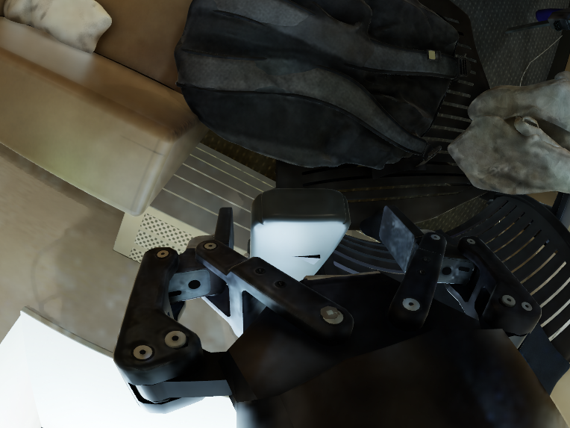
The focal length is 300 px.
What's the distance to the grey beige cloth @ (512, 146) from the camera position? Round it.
16 in
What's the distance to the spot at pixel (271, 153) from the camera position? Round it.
17 in
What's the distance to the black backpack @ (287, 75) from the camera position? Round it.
15 in
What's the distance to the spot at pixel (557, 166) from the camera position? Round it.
13 in
